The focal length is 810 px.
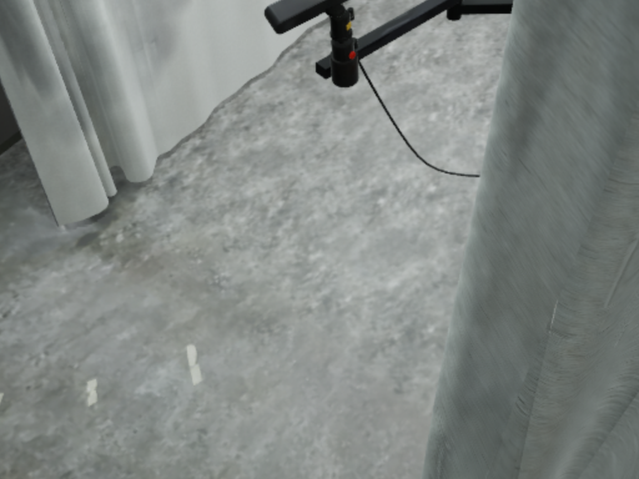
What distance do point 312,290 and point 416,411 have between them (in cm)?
47.6

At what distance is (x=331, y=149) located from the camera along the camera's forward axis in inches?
106.92

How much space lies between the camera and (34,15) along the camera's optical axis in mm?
1993

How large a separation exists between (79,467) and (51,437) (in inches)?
4.68

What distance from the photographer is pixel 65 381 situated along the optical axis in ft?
7.17

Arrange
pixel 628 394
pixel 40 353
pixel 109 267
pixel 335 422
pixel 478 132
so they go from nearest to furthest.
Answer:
pixel 628 394, pixel 335 422, pixel 40 353, pixel 109 267, pixel 478 132

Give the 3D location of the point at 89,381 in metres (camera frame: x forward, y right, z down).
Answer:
(2.184, -0.616, 0.379)

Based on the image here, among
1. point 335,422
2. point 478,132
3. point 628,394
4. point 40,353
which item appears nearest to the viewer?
point 628,394

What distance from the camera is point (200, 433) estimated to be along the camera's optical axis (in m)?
2.07

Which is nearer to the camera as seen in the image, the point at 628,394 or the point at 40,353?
the point at 628,394

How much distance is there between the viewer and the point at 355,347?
221.8 centimetres

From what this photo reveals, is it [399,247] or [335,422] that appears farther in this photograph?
[399,247]

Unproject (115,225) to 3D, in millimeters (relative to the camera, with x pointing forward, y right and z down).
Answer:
(2535, -637, -45)

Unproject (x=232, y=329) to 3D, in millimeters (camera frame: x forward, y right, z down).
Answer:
(2270, -242, 253)

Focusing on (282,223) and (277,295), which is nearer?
(277,295)

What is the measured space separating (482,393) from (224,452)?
52.90 inches

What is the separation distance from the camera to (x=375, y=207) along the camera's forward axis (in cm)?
254.0

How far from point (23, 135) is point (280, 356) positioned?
0.93m

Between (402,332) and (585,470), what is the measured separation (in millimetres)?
994

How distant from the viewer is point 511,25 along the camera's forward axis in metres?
0.57

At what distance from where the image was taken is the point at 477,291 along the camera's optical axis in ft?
2.47

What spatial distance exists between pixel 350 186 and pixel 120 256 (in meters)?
0.75

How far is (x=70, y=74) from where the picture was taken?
219.9cm
